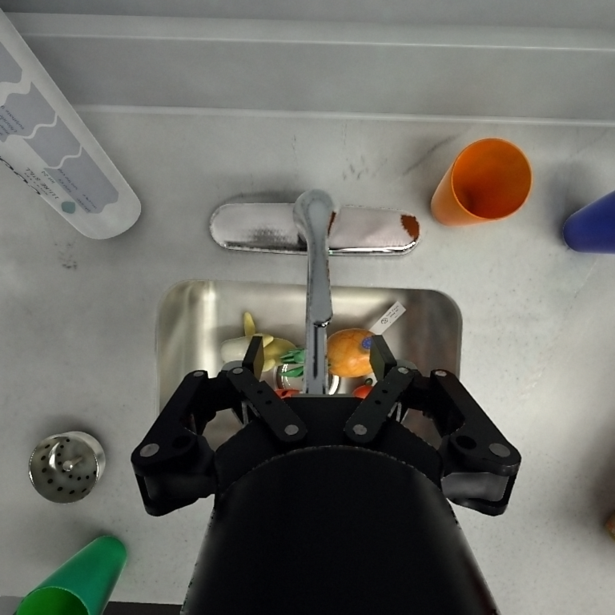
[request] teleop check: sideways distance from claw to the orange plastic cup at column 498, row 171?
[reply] right 196 mm
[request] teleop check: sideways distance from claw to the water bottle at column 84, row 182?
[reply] left 218 mm
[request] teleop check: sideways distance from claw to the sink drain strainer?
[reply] left 318 mm
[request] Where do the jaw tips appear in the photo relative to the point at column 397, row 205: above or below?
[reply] below
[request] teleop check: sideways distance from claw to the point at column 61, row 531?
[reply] left 323 mm
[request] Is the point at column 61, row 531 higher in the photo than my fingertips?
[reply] no
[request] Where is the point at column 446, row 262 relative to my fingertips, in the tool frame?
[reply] right 166 mm, then up 24 mm, then forward 170 mm
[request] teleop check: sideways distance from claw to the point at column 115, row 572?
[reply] left 232 mm
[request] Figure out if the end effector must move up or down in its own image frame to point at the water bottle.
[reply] up
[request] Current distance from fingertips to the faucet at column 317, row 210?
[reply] 113 mm
